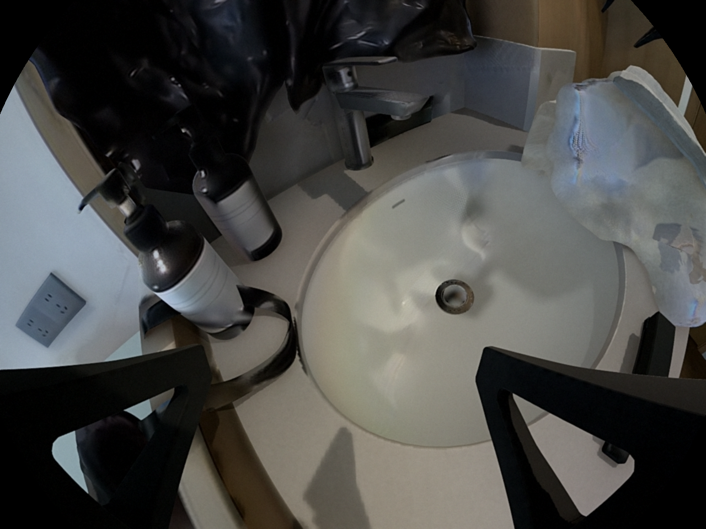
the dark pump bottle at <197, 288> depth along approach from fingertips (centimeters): 9.5
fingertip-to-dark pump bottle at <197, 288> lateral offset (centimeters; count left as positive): 11.0
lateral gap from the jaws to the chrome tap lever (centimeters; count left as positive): -1.8
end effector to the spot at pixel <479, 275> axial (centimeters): 30.0
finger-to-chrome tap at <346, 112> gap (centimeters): 30.0
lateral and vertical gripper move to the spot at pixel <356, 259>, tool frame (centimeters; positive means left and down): [-0.8, 3.4]
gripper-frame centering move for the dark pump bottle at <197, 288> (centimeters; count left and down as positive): [11.0, 1.1]
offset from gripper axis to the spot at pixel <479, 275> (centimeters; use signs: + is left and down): [-20.1, 6.9]
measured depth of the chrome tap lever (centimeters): 19.7
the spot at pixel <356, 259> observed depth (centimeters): 33.9
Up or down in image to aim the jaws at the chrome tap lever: up
